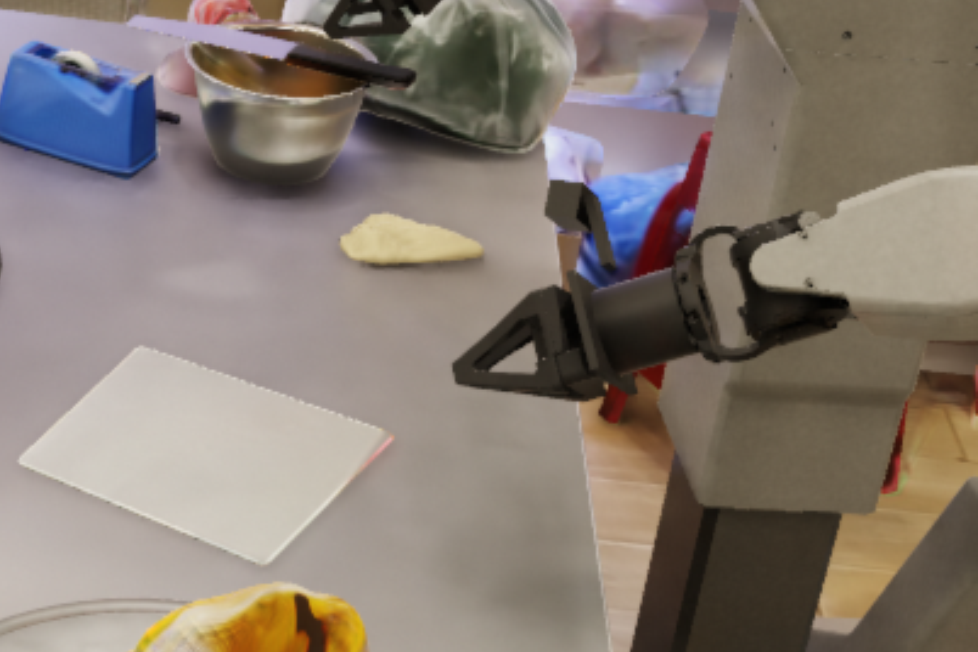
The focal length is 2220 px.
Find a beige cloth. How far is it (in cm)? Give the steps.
Pixel: (400, 242)
Edges: (338, 238), (471, 238)
Apparent size = 471 - 338 = 133 px
Actual size ~ 11.7 cm
Distance from the camera = focal length * actual size / apparent size = 2220 * 11.7 / 133 = 195.3 cm
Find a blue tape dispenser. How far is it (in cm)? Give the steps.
Pixel: (117, 103)
Edges: (2, 86), (157, 132)
Apparent size = sqrt((157 - 2)**2 + (132 - 86)**2) = 162 px
Actual size ~ 14.6 cm
Distance from the camera = focal length * actual size / apparent size = 2220 * 14.6 / 162 = 200.1 cm
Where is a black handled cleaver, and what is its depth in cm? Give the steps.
Pixel: (317, 62)
Edges: (136, 16), (414, 82)
Apparent size = sqrt((414 - 136)**2 + (82 - 16)**2) = 286 px
Actual size ~ 27.5 cm
Distance from the camera = focal length * actual size / apparent size = 2220 * 27.5 / 286 = 213.5 cm
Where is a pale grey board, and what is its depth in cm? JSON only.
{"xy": [222, 443], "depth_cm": 162.5}
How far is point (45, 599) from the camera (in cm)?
144.1
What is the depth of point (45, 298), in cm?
179.0
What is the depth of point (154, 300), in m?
1.809
